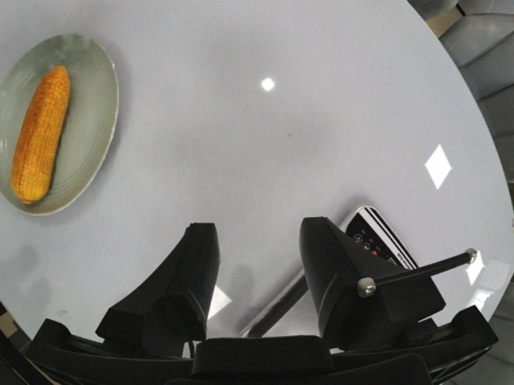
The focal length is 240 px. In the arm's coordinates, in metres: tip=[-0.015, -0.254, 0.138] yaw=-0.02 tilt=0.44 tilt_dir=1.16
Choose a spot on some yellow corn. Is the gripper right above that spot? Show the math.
Yellow corn: pixel (35, 140)
Spot straight below the gripper: (240, 215)
Offset right in the image ≈ -0.187 m
Offset up in the image ≈ 0.079 m
Image right, in the arm's axes = (cos(yaw), sin(yaw)) = (cos(-0.02), sin(-0.02)) = (1.000, -0.020)
Image up, in the arm's axes = (-sin(yaw), cos(yaw)) = (0.020, 1.000)
Move = offset right × image right + offset up × image up = -0.187 × (1.000, -0.020) + 0.079 × (0.020, 1.000) = (-0.185, 0.083) m
Target = tip + move = (-0.015, -0.254) + (-0.185, 0.083) = (-0.200, -0.171) m
Length of the move = √((-0.185)² + 0.083²) = 0.203 m
Lined up (within 0.02 m)? 0.203 ≥ 0.02, so no
